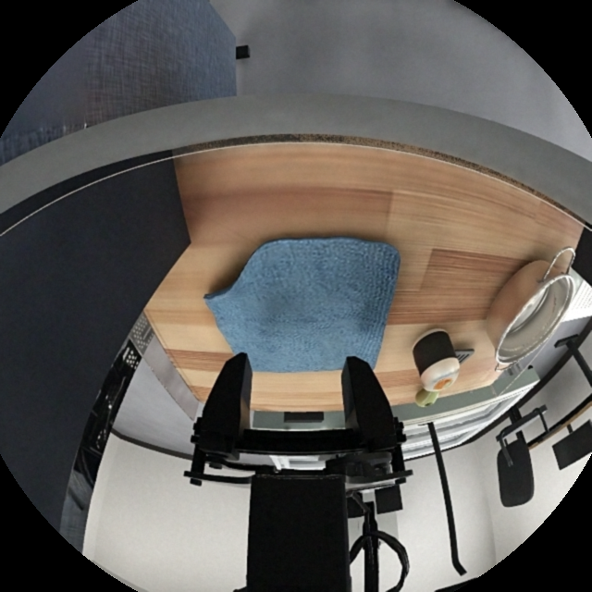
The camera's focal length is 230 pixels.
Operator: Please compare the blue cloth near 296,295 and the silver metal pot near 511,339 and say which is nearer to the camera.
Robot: The blue cloth.
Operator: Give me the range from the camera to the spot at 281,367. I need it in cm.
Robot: Approximately 17.0 cm.
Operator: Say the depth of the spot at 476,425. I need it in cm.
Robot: Approximately 41.8 cm.
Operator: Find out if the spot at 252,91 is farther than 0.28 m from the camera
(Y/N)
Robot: Y.
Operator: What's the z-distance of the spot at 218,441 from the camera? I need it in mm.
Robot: Approximately 79 mm.
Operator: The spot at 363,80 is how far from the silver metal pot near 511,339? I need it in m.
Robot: Approximately 0.610 m.
